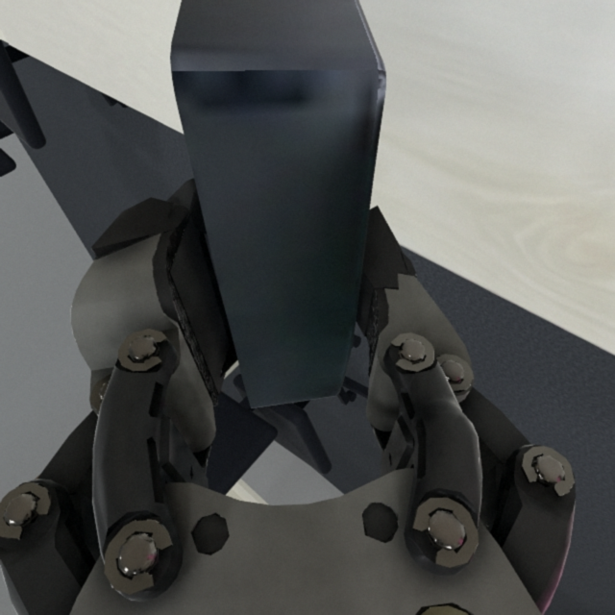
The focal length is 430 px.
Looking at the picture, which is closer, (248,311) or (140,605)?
(140,605)

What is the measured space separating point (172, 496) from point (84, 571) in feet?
0.060

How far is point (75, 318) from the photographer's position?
0.082 metres

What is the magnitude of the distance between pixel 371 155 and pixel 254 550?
0.067m

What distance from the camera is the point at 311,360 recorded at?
0.133 metres

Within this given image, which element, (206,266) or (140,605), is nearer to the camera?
(140,605)

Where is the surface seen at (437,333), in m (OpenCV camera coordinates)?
(0.030, 0.006, 0.098)

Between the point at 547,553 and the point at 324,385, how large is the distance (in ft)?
0.283

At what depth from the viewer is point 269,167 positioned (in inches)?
3.00

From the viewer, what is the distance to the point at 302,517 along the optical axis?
6.7 cm

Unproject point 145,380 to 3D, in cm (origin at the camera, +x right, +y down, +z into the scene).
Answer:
(-2.7, 1.2, 7.4)

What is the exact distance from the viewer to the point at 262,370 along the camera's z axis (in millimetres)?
134

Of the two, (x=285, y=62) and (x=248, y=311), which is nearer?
(x=285, y=62)

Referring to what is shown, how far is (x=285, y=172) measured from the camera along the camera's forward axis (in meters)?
0.077

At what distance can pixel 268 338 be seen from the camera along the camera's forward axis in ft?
0.394

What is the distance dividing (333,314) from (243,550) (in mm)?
63

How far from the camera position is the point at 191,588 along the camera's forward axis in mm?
61

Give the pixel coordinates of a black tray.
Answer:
(262, 154)
